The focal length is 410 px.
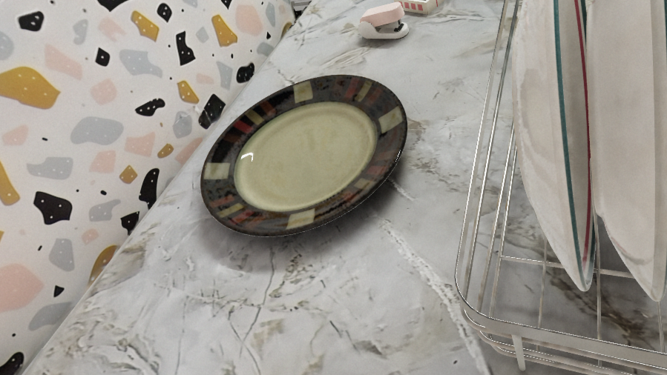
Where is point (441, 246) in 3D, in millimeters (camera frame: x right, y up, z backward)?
(87, -47, -332)

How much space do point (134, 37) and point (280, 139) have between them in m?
0.240

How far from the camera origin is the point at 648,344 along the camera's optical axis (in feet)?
0.801

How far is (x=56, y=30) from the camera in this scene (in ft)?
1.495

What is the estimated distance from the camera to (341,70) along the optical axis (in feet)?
1.802

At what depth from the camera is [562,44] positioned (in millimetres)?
283

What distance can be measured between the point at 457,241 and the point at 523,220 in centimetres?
5.4

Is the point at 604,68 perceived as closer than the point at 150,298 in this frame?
Yes

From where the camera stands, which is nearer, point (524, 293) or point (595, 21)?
point (595, 21)

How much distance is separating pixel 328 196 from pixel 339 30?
338 mm

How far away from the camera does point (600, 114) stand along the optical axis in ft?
0.569

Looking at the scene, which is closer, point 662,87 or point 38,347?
point 662,87

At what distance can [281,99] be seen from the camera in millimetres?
505

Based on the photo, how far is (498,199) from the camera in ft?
0.913

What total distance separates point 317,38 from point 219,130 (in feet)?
0.688

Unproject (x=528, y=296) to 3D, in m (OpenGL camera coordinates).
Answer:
(0.135, -0.075, -0.285)

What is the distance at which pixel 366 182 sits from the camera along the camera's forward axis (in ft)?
1.222

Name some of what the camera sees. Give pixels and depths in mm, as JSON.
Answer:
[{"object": "silver wire dish rack", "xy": [633, 354], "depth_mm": 153}, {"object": "white plate", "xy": [622, 37], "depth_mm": 155}, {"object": "pink mini stapler", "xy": [391, 14], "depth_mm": 530}]
